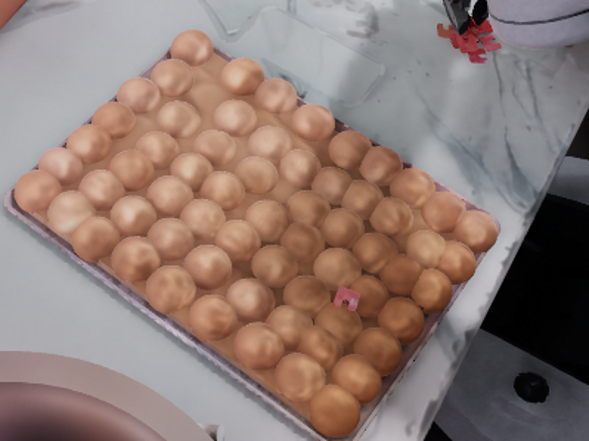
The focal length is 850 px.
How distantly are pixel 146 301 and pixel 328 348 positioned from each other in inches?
7.44

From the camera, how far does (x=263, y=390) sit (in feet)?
2.718

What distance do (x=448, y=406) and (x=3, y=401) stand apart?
0.867 meters

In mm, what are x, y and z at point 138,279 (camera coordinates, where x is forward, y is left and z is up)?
(850, 158, -60)

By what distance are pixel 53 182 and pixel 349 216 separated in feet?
1.036

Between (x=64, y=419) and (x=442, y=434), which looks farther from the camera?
(x=442, y=434)

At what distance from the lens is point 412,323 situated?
0.868 meters

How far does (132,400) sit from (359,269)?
416mm

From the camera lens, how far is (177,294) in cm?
83.8

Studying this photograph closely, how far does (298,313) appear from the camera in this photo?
850 mm

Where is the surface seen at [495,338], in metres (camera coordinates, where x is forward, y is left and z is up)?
(1.308, -0.296, -0.176)

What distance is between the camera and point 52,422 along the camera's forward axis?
0.572 meters

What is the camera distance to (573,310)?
1457mm

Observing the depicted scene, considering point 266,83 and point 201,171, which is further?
point 266,83

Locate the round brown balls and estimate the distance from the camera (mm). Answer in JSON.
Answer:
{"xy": [238, 235], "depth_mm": 880}

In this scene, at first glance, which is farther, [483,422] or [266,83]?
[483,422]

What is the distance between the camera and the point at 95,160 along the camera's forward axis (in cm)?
91.3

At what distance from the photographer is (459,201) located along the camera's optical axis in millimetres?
951
